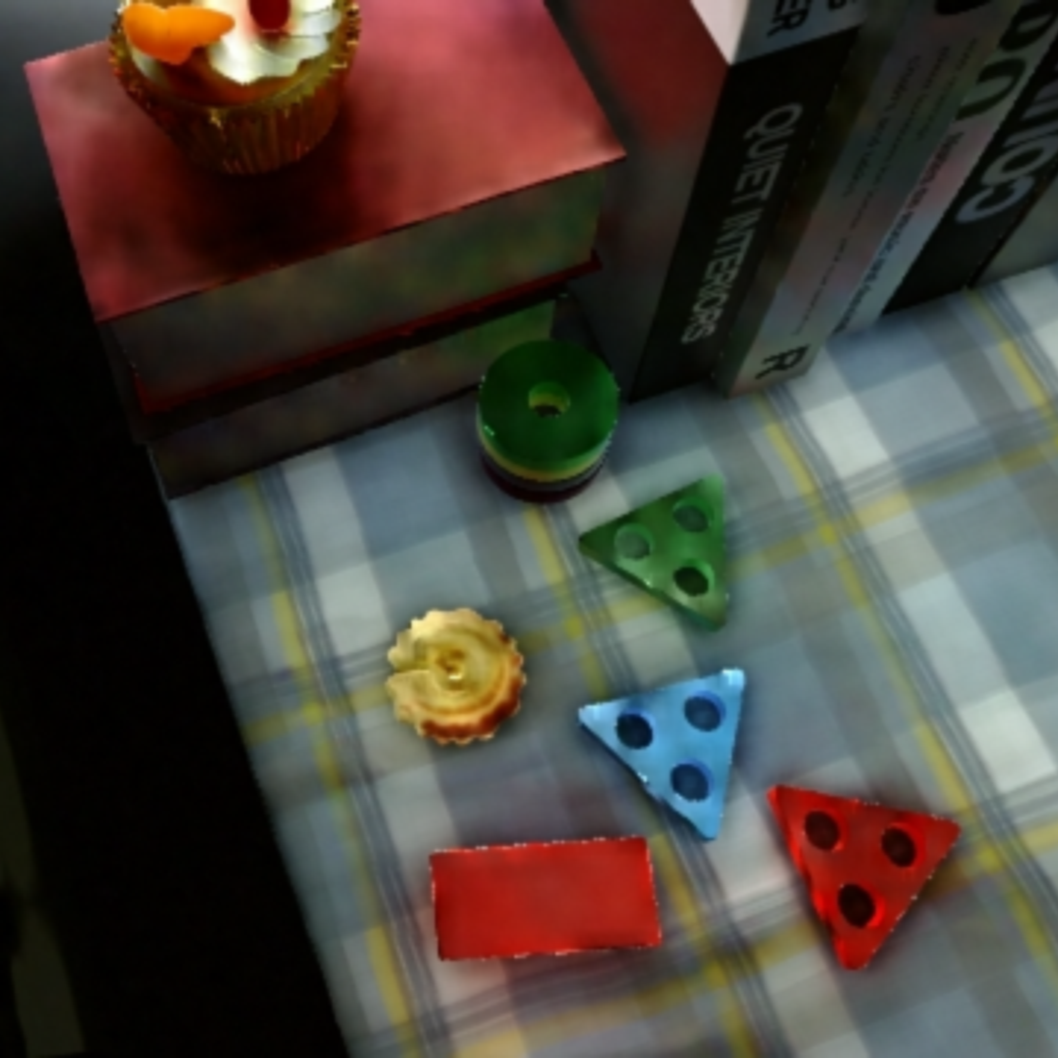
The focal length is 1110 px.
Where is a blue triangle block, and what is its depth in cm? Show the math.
Position in the image: (656, 712)
Endpoints: (657, 690), (695, 834)
Size in the image = √((695 - 657)² + (834 - 690)²) = 149 px
Real size ≈ 4.3 cm
Distance from the camera = focal length × real size / size in the image = 1110 × 4.3 / 149 = 32.0 cm
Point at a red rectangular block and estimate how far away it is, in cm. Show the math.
Position in the image: (609, 906)
Endpoints: (435, 906), (655, 891)
Size in the image = √((655 - 435)² + (906 - 891)²) = 221 px
Real size ≈ 6.0 cm
Distance from the camera = focal length × real size / size in the image = 1110 × 6.0 / 221 = 30.1 cm
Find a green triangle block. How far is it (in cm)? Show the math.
Position in the image: (668, 551)
Endpoints: (581, 552), (725, 552)
Size in the image = 725 - 581 = 144 px
Real size ≈ 4.5 cm
Distance from the camera = focal length × real size / size in the image = 1110 × 4.5 / 144 = 34.7 cm
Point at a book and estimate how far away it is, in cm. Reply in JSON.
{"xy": [806, 260], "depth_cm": 31.0}
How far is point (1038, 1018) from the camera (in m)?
0.306
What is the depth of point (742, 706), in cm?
34.3
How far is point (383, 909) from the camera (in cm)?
32.7
